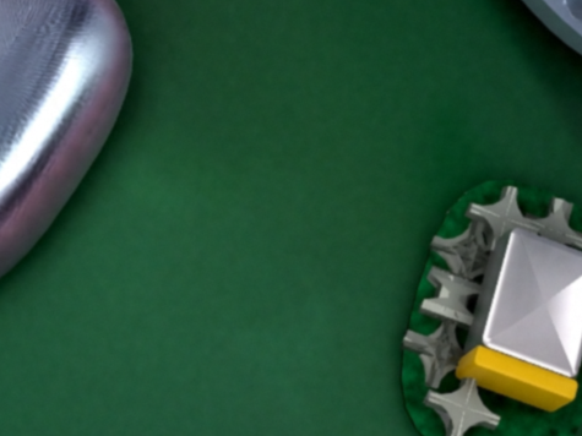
<question>Is the separation between the circuit board at (515, 391) and the camera under 20 inches? (yes/no)</question>
<answer>yes</answer>
<question>Is the separation between the surface at (300, 410) and the camera under 5 inches? (yes/no)</question>
<answer>no</answer>
<question>Is the separation between the surface at (482, 157) and the camera under 20 inches? (yes/no)</question>
<answer>yes</answer>
